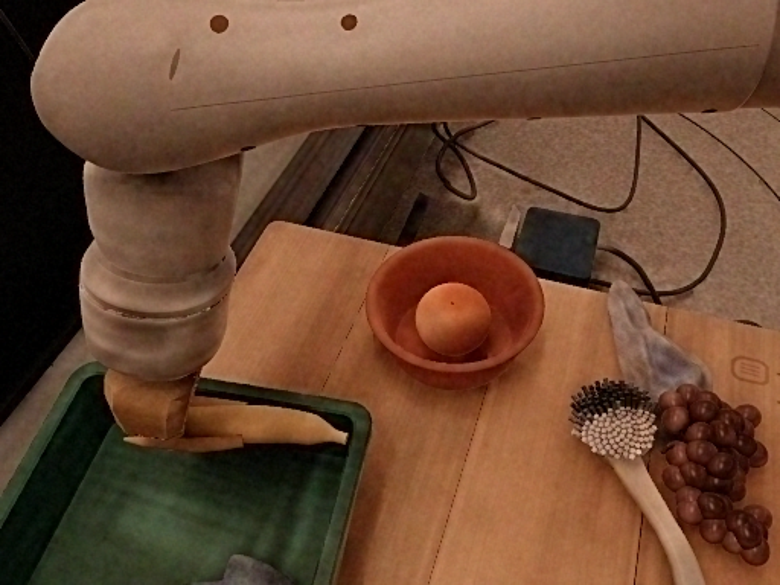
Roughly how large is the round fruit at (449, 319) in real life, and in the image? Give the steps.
Real size ≈ 6.9 cm
Edges: (416, 319), (490, 319)
Apparent size = 490 - 416 = 74 px
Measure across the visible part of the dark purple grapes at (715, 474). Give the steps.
Real size ≈ 13.1 cm
Edges: (709, 390), (720, 543)
Apparent size = √((720 - 709)² + (543 - 390)²) = 153 px
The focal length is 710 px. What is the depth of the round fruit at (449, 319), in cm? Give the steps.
Depth = focal length × real size / apparent size = 710 × 6.9 / 74 = 66.2 cm
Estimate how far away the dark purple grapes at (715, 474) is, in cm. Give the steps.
Depth = focal length × real size / apparent size = 710 × 13.1 / 153 = 60.8 cm
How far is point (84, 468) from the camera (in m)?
0.623
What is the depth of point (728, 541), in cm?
54.2
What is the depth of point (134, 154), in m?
0.313
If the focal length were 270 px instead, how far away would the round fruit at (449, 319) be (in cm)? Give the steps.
Depth = focal length × real size / apparent size = 270 × 6.9 / 74 = 25.2 cm
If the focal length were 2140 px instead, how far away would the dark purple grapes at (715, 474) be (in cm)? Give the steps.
Depth = focal length × real size / apparent size = 2140 × 13.1 / 153 = 183.2 cm
